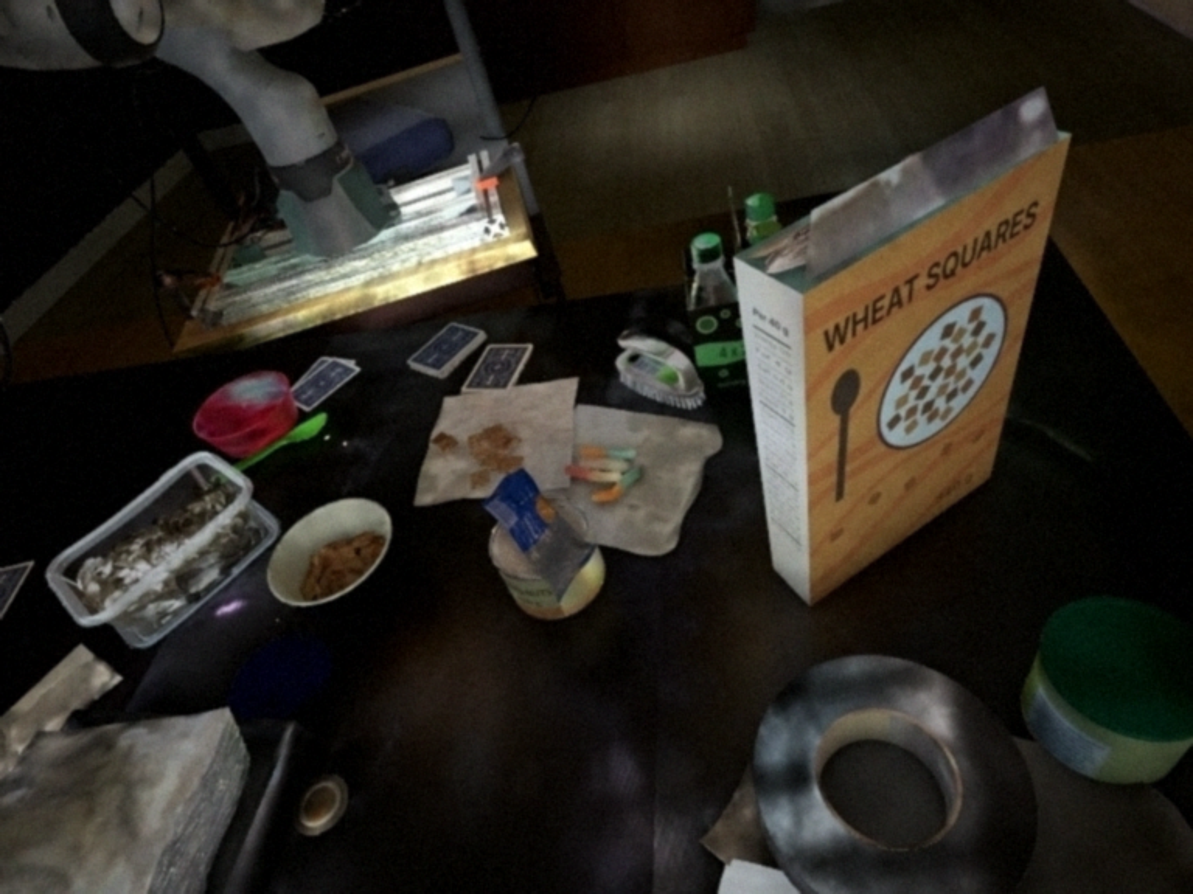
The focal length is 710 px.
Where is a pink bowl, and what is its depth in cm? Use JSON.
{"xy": [263, 399], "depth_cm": 91.4}
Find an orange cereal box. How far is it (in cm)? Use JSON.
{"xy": [918, 339], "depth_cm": 42.5}
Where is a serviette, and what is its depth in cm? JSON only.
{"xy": [670, 446], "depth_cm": 70.2}
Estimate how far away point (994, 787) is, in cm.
39.8
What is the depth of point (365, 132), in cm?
137.6
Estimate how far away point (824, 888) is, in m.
0.38
